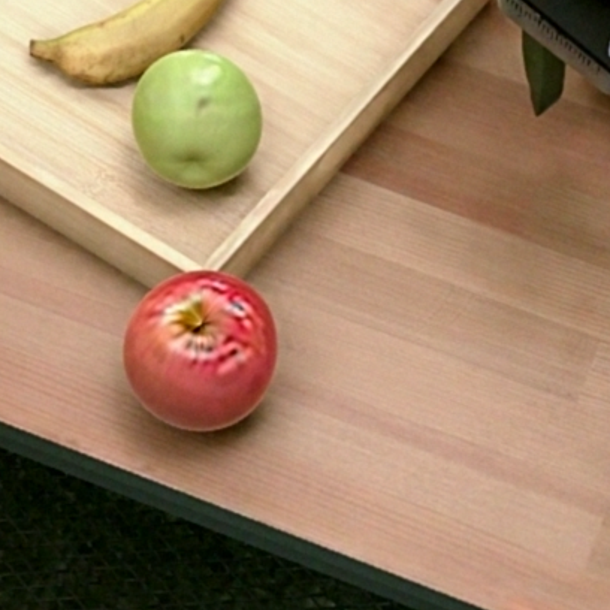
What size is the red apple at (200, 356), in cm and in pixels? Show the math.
Actual span ≈ 7.8 cm
Endpoints: (200, 270), (200, 430)
Span in pixels = 430 - 270 = 160 px
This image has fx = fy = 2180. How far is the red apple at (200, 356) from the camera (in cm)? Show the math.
Depth = focal length · actual span / span in pixels = 2180 · 7.8 / 160 = 106.3 cm
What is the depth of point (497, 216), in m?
1.208
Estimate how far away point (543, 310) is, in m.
1.174
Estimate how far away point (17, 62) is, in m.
1.227
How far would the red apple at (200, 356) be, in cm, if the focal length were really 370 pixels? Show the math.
Depth = focal length · actual span / span in pixels = 370 · 7.8 / 160 = 18.0 cm
